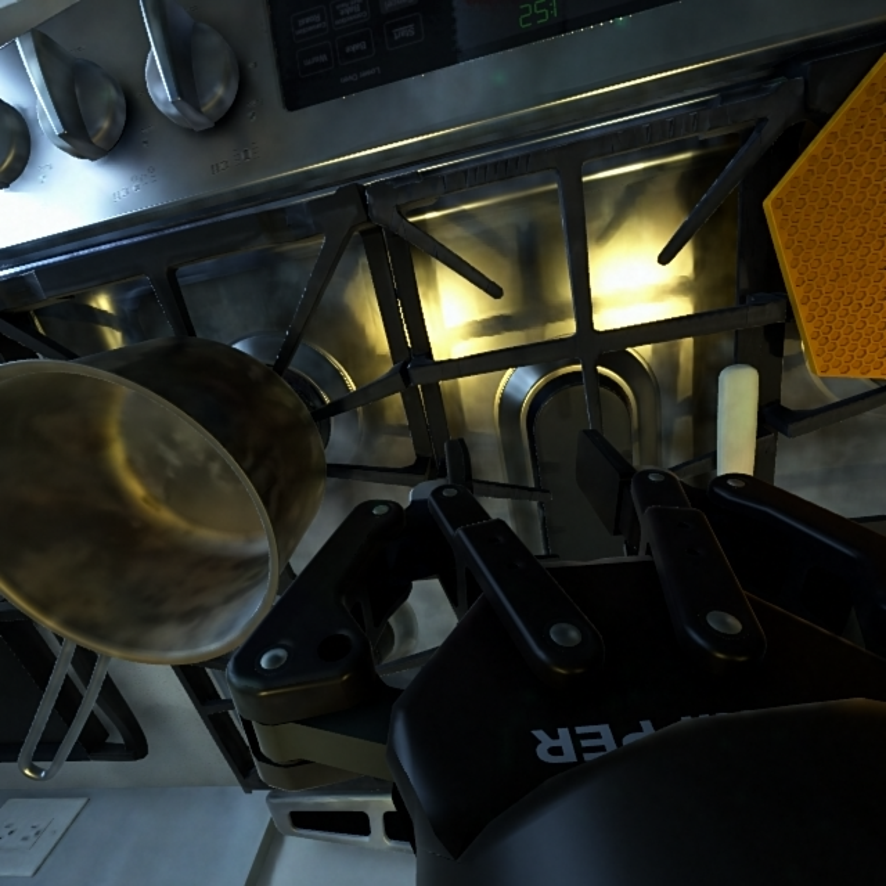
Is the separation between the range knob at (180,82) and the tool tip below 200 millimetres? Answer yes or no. No.
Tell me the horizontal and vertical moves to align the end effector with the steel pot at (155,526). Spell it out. Left: two hundred twenty-nine millimetres / down: one hundred fourteen millimetres.
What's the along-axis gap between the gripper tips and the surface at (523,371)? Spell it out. One hundred eighty-five millimetres.
